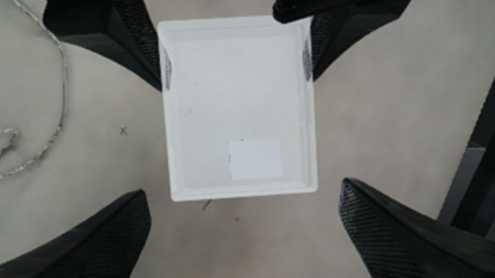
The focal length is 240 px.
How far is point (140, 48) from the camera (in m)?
0.121
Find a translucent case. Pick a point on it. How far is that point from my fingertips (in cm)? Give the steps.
Where the fingertips would meet: pixel (243, 201), depth ≈ 12.0 cm
Translucent case: pixel (228, 72), depth ≈ 14.2 cm
Forward = object depth − fingertip depth = 14.2 − 12.0 = 2.2 cm
Right of the fingertips ≈ -0.9 cm
Down from the fingertips ≈ -7.1 cm
Total distance = √(forward² + right² + down²) = √(2.2² + (-0.9)² + (-7.1)²) = 7.5 cm
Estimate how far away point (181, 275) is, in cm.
23.1
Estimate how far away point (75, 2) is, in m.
0.094
